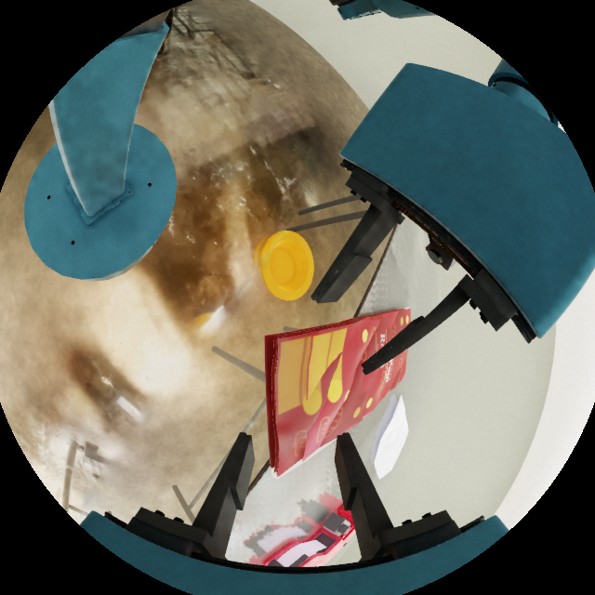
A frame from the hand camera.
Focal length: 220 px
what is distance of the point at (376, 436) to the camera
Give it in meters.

0.273 meters

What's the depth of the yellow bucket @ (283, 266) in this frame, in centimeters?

130.0 centimeters

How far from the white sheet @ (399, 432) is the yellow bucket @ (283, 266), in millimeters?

1090 millimeters

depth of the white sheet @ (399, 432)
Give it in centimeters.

37.2 centimeters

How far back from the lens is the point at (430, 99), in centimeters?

6.1 centimeters

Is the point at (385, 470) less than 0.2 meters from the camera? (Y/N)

N

